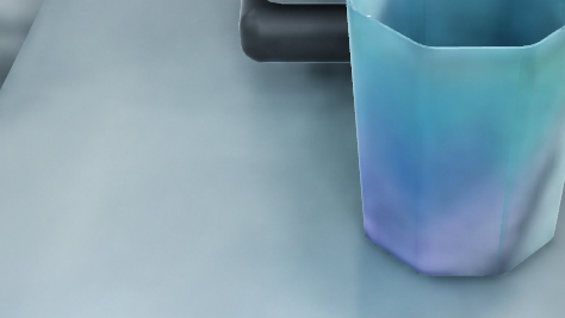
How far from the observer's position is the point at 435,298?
61.64 inches

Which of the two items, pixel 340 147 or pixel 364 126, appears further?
pixel 340 147

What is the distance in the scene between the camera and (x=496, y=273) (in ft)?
5.188

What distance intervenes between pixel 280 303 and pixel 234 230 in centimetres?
11.3

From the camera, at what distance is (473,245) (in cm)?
155.6

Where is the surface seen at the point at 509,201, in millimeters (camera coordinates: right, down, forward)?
(208, 39, 1516)

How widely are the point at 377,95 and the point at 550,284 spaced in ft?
0.861

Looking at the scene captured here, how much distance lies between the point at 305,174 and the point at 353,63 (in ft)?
0.814

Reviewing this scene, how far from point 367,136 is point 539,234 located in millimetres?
203

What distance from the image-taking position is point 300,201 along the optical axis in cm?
167.7

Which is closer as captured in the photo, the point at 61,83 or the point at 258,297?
the point at 258,297

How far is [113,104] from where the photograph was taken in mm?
1809

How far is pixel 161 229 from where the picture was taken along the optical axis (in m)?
1.651

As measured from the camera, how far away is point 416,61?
140.9cm

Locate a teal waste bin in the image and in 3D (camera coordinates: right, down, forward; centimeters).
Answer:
(457,104), at (15.2, -4.8, 143.4)

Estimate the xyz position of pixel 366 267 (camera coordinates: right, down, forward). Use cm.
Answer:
(8.1, 10.5, 160.1)

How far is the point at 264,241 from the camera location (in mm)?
1633

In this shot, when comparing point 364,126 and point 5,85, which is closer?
point 364,126
